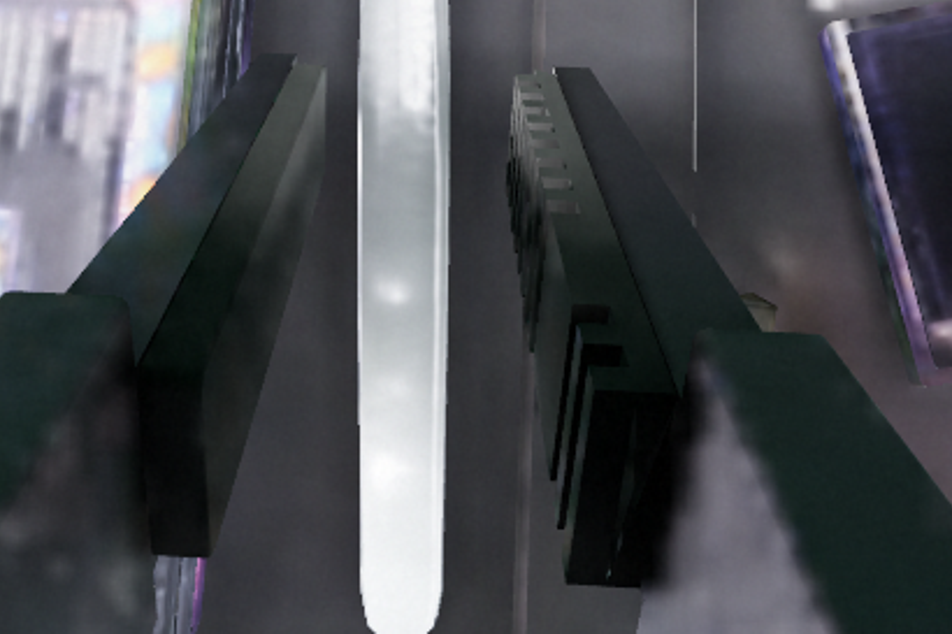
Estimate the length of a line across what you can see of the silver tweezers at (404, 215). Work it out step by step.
True span ≈ 1.2 cm
Edge pixels: (357, 215), (448, 215)
Span in the image = 448 − 357 = 91 px
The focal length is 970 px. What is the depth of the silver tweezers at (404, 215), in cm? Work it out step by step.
Depth = focal length × true span / span in the image = 970 × 1.2 / 91 = 12.8 cm
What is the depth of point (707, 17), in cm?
13.6
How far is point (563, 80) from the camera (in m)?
0.09
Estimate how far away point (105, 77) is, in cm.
11.3
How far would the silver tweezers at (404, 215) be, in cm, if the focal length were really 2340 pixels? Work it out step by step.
Depth = focal length × true span / span in the image = 2340 × 1.2 / 91 = 30.9 cm
